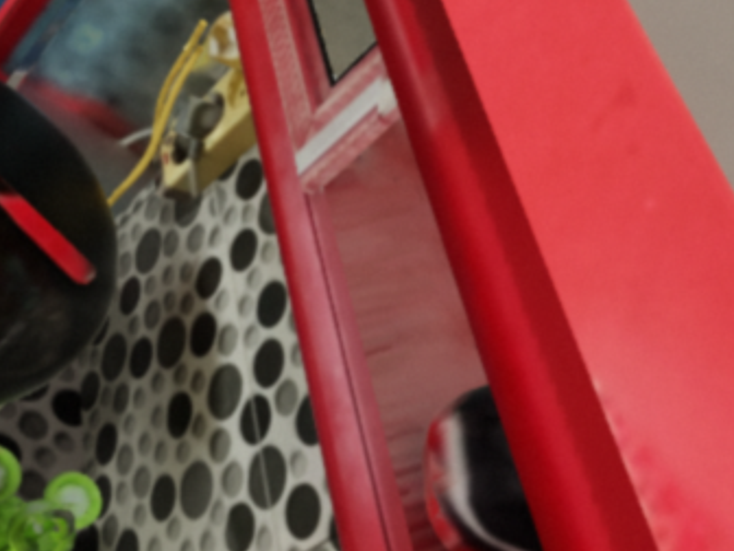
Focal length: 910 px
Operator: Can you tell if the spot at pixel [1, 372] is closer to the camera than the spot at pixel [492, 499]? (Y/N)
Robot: N.
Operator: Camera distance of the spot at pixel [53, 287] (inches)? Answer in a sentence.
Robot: I'd say 25.0in.
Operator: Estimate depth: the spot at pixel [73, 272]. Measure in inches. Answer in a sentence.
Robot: The camera is 24.7in from the spot at pixel [73, 272].
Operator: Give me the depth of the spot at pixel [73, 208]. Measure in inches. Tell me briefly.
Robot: 26.8in, roughly.
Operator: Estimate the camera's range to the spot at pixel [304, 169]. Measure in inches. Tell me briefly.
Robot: 15.3in or so.
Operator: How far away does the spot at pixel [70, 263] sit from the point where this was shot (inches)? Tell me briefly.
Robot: About 24.8in.
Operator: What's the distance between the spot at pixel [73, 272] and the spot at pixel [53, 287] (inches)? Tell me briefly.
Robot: Roughly 0.8in.
